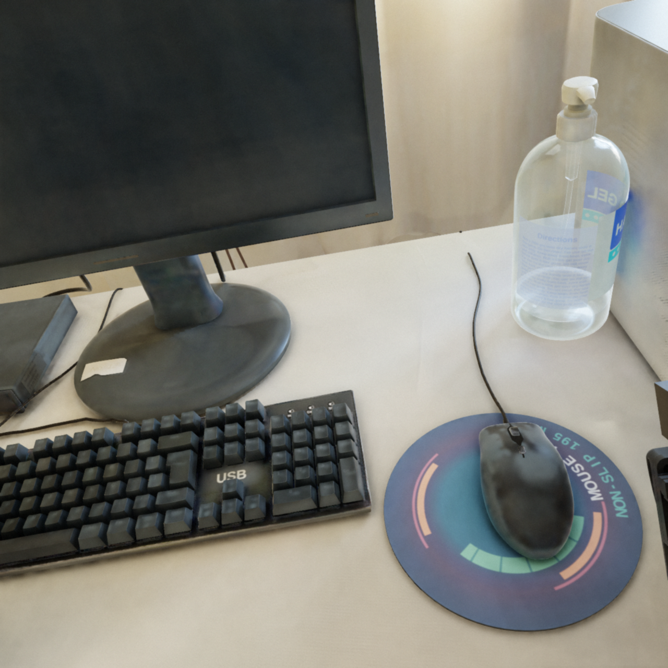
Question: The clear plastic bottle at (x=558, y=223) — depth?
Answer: It's roughly 0.508 metres from the lens.

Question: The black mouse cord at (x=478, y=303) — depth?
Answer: It's roughly 0.660 metres from the lens.

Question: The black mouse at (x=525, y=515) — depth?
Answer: It's roughly 0.423 metres from the lens.

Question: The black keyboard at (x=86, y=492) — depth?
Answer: It's roughly 0.511 metres from the lens.

